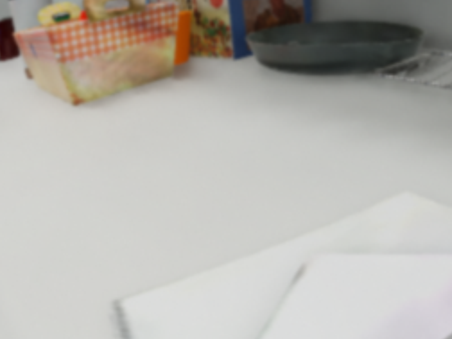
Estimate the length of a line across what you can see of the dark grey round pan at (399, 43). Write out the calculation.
Physical span: about 20.7 cm
Edges: (251, 48), (419, 48)
Span in the image = 419 - 251 = 168 px
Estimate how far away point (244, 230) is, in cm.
20.0
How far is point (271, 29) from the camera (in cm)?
61.4
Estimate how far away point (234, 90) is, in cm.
43.6
